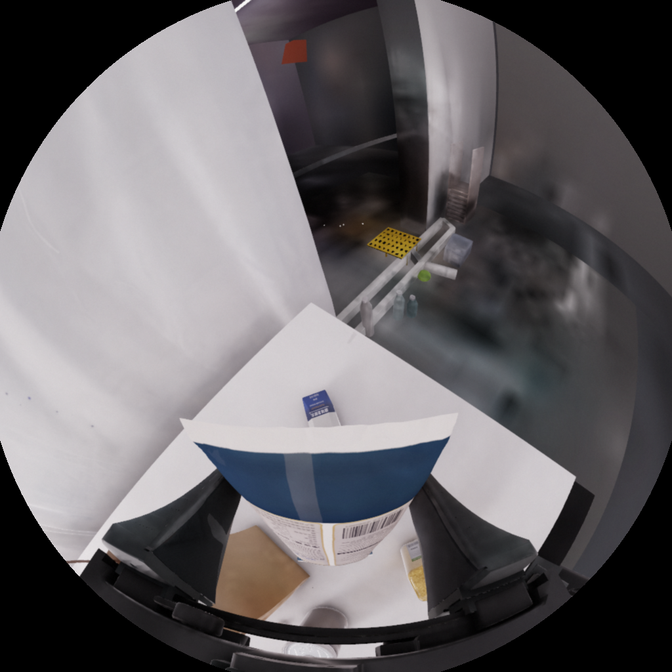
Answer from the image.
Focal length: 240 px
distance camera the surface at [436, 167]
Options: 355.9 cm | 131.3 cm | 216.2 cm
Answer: 131.3 cm
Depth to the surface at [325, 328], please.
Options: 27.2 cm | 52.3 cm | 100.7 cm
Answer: 52.3 cm
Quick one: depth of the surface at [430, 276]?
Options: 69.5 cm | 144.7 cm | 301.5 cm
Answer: 144.7 cm
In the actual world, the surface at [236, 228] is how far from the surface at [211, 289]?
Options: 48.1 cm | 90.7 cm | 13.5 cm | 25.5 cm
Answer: 13.5 cm
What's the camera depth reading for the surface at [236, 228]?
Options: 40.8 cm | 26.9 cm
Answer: 40.8 cm
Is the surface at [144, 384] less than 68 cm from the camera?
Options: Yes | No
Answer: Yes
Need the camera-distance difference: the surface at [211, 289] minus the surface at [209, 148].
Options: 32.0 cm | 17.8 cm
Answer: 17.8 cm
